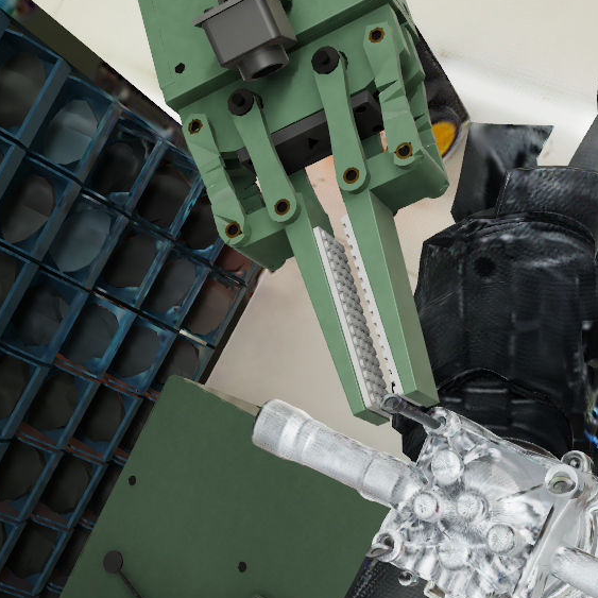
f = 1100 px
- Report the depth value at the spot at pixel (497, 166). (in inches) Just the number.
= 20.6
- What's the depth to the spot at pixel (547, 588) in inches? Just the number.
= 16.0
- Please tell me the depth of the spot at pixel (594, 302) as seen from the camera. (in inches) Just the number.
= 21.2
- Estimate the camera's range to the spot at pixel (182, 112). (in inches) Just the number.
= 16.4
- The spot at pixel (360, 529) or the spot at pixel (312, 442): which one is nearer the camera?
= spot at pixel (312, 442)
- Calculate the distance from the spot at pixel (360, 529) to the spot at pixel (594, 302). (in inches) Just the number.
= 30.4
- Say the depth of the spot at pixel (207, 564). (in inches) Just the number.
= 52.4
